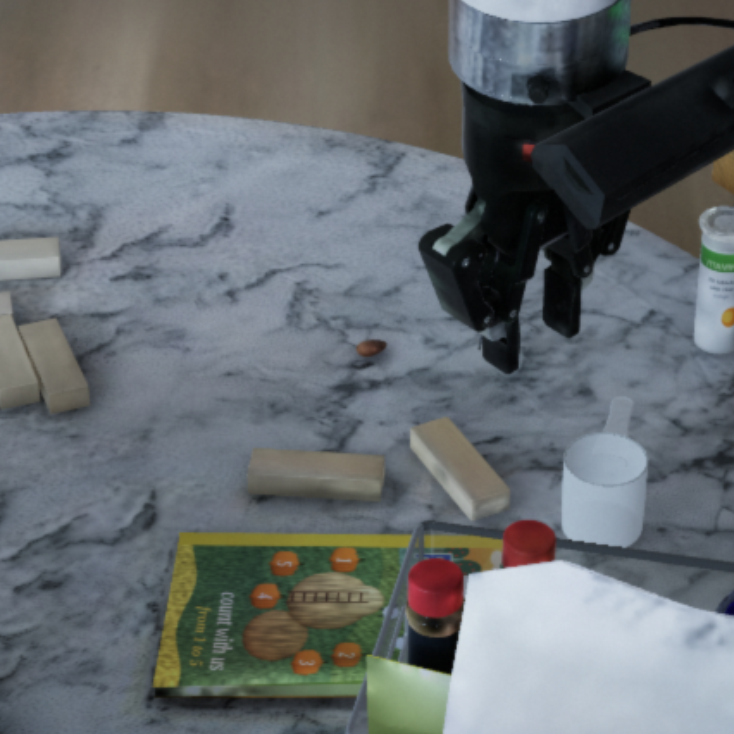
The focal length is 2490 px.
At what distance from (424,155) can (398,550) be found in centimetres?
42.4

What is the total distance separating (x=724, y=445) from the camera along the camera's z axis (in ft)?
4.701

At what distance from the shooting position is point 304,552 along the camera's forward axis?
1.347 meters

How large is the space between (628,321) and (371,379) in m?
0.168

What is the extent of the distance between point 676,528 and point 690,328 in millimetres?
193

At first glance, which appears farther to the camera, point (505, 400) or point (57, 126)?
point (57, 126)

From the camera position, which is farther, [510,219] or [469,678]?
[510,219]

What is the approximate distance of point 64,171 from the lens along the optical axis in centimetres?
168.3

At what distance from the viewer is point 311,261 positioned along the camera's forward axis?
1592 mm

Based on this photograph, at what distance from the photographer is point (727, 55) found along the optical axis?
1216 millimetres

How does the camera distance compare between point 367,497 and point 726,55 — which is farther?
point 367,497

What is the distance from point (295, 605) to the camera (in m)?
1.309

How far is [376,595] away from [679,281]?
362 mm

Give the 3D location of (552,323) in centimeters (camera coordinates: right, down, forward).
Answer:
(10.0, -2.4, 134.8)

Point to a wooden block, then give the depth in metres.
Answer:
(452,460), 1.399 metres

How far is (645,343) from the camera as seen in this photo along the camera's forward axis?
4.970ft

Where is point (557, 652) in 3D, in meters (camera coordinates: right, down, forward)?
(0.075, 0.112, 0.983)

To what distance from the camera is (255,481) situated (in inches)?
54.87
